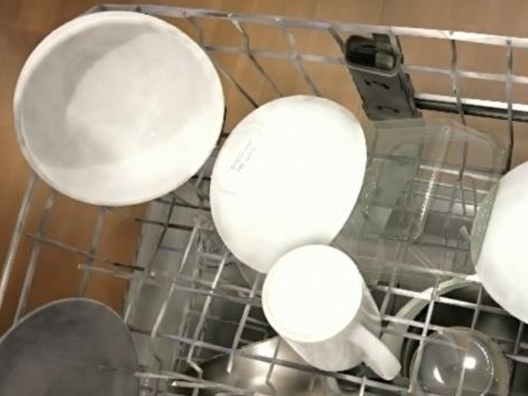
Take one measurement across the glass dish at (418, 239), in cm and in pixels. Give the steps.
True size ≈ 14.3 cm
Edges: (398, 283), (439, 117)
Apparent size = sqrt((439 - 398)^2 + (283 - 117)^2) = 171 px
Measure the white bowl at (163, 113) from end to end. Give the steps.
True size ≈ 16.5 cm
Edges: (13, 108), (224, 108)
Apparent size = 224 - 13 = 211 px
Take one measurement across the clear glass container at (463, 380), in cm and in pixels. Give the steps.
True size ≈ 7.0 cm
Edges: (409, 382), (508, 382)
Apparent size = 508 - 409 = 99 px
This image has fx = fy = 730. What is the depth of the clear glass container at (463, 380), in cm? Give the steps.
Depth = focal length * true size / apparent size = 730 * 7.0 / 99 = 51.6 cm
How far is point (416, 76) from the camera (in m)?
1.332
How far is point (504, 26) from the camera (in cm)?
131.3
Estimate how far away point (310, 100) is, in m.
0.624
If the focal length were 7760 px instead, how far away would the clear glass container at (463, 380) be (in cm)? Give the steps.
Depth = focal length * true size / apparent size = 7760 * 7.0 / 99 = 548.7 cm
